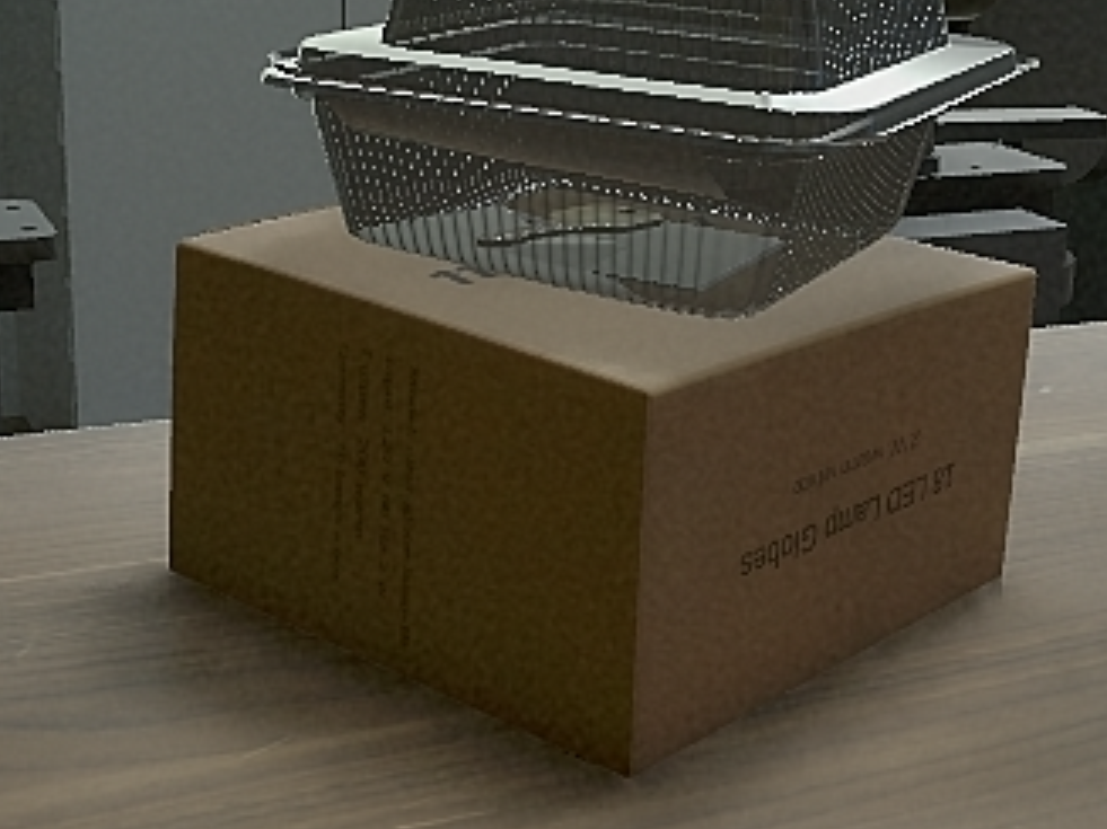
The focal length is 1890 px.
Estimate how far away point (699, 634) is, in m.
0.395
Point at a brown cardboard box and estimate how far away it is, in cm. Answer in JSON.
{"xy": [607, 603], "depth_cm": 38.2}
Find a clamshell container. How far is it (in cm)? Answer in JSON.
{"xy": [729, 140], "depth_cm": 37.4}
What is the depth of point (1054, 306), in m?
0.924
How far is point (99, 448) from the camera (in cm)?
56.7
